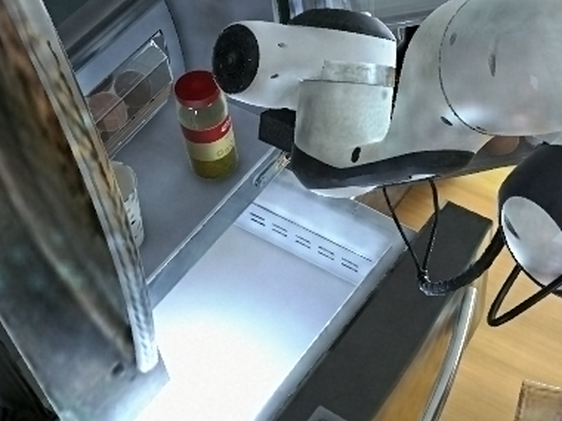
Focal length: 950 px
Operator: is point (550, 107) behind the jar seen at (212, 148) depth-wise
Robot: No
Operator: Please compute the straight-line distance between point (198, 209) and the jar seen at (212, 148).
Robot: My estimate is 0.09 m.
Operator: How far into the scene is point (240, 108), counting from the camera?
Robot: 1.50 m from the camera.
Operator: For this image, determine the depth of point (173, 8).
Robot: It's about 1.42 m away.
